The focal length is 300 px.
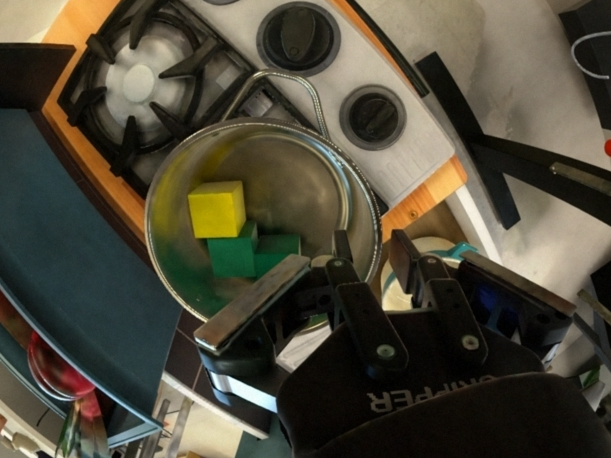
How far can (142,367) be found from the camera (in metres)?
0.147

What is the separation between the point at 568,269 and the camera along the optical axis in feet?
3.090

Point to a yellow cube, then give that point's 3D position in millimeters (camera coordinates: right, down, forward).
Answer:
(226, 200), at (-48, -17, 174)

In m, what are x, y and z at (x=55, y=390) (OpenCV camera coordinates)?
(-0.147, 0.093, 0.111)

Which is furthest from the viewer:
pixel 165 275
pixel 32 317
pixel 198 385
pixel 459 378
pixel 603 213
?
pixel 603 213

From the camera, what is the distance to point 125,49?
17.6 centimetres

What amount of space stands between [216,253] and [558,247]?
129.8 cm

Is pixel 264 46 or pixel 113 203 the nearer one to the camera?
pixel 264 46

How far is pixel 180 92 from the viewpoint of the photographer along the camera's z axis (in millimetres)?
194

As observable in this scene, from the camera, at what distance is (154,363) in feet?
0.518

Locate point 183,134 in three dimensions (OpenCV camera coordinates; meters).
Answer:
(-0.087, -0.066, 0.190)

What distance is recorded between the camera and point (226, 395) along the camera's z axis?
83mm

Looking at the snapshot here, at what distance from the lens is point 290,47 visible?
0.165 m

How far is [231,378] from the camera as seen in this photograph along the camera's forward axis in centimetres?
8.0

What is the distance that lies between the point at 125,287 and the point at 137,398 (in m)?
0.081

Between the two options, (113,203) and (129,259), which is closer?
(129,259)

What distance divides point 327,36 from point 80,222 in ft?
0.713

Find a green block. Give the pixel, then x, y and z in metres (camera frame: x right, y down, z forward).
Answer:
[228,254], at (-0.050, 0.017, 0.188)

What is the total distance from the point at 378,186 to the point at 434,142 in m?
0.057
